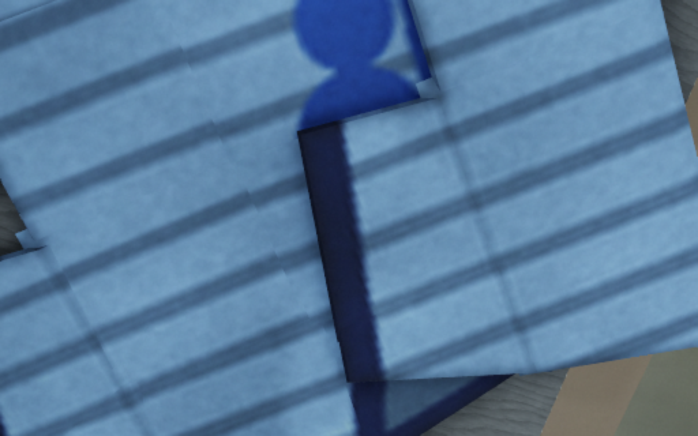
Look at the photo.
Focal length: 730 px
Question: So how far away from us is pixel (150, 338) in this picture?
Answer: About 26.6 centimetres.

Question: i need the depth for pixel (476, 368)
Answer: About 27.7 centimetres.

Question: quick q: pixel (479, 111) under 50 centimetres from the cam? Yes or no?
Answer: Yes.

Question: how far away is pixel (150, 338) from pixel (449, 312)
Answer: About 11.0 centimetres.

Question: What is the distance between the camera and pixel (244, 158)?
Answer: About 25.1 centimetres.

Question: distance from camera to pixel (449, 312)?
Answer: About 26.9 centimetres.

